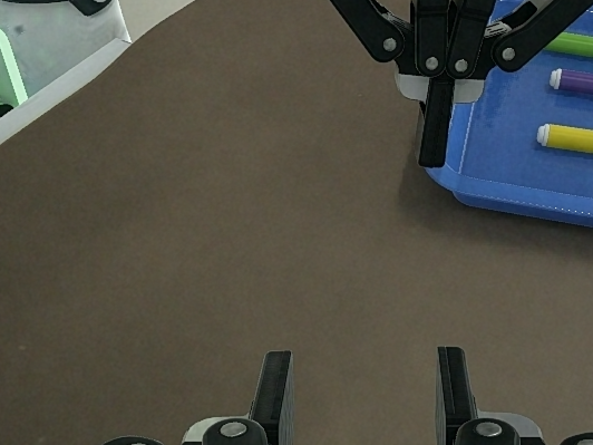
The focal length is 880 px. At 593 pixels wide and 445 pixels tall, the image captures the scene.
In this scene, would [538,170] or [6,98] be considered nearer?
[538,170]

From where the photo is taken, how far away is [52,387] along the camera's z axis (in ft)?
1.49

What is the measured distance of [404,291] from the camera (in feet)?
1.66

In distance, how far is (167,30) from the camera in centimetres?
70.7

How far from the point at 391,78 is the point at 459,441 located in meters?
0.54

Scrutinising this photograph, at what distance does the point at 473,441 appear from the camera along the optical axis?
157 mm

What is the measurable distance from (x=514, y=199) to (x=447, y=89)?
19.4 centimetres

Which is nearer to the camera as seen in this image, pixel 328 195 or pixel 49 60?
pixel 328 195

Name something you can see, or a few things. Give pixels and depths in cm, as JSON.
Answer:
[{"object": "green pen", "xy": [580, 41], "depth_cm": 68.9}]

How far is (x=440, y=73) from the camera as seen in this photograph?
34.0cm

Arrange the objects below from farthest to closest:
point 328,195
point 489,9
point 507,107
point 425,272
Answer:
point 507,107, point 328,195, point 425,272, point 489,9

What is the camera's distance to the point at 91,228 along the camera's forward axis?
544 mm

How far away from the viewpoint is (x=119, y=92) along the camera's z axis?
655mm

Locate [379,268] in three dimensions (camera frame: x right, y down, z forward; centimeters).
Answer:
(4.9, 2.7, 51.9)

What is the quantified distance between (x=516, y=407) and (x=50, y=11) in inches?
20.23

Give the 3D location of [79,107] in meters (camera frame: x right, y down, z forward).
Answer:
(-0.151, -0.080, 0.640)

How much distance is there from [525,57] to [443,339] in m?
0.19

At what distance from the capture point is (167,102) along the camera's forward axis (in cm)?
64.6
